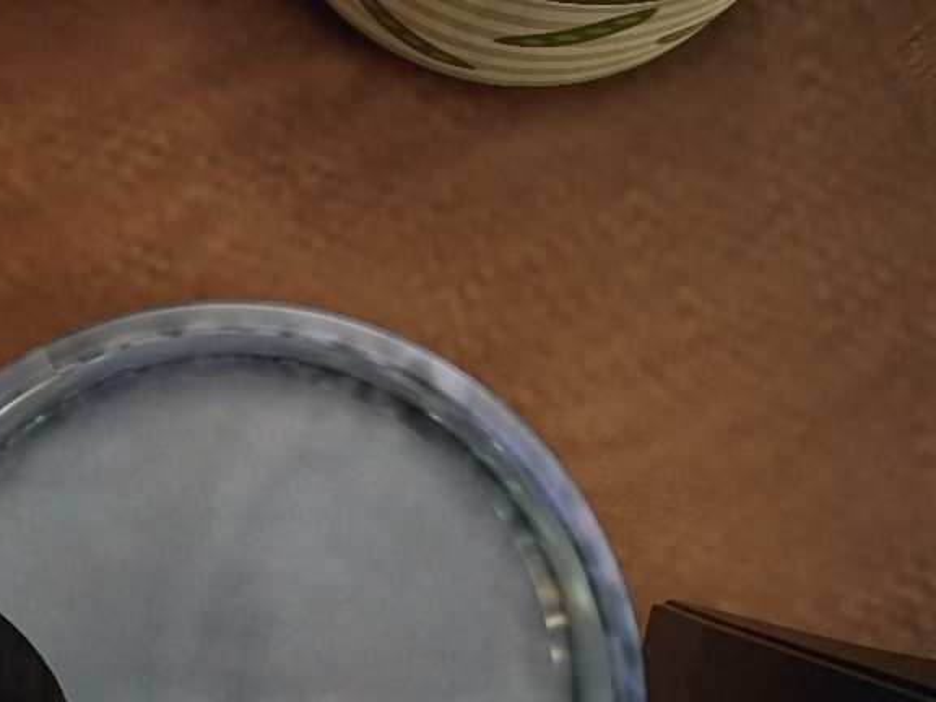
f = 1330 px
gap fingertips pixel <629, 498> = 4.9 cm
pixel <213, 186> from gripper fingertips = 5.5 cm
